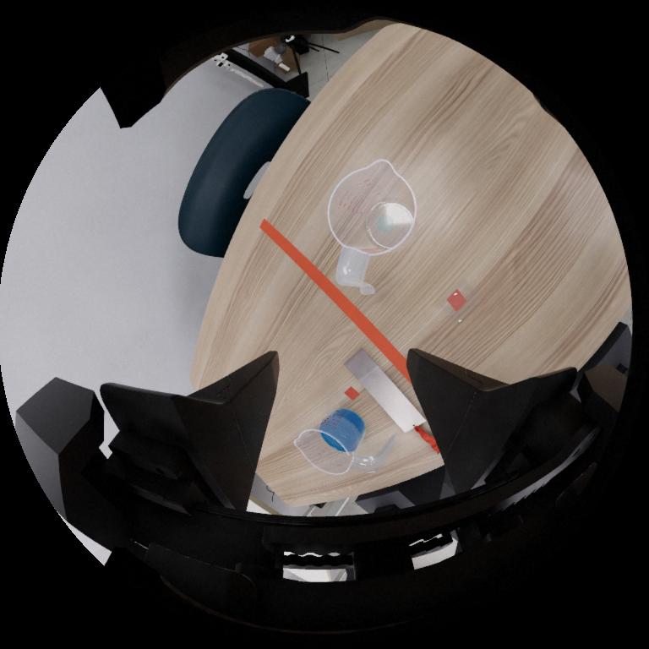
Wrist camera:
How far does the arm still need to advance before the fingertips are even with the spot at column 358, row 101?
About 23.9 cm
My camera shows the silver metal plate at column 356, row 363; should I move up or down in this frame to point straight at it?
Down
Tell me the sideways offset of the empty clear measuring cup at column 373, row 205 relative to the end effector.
5.8 cm to the right
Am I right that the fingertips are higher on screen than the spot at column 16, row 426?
Yes
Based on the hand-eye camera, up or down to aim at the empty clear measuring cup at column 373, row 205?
Up
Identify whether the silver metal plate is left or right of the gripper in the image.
Right
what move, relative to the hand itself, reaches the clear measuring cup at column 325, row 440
0.4 cm to the left, 26.6 cm down and 17.2 cm forward
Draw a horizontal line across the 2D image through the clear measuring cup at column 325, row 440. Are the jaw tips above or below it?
Above
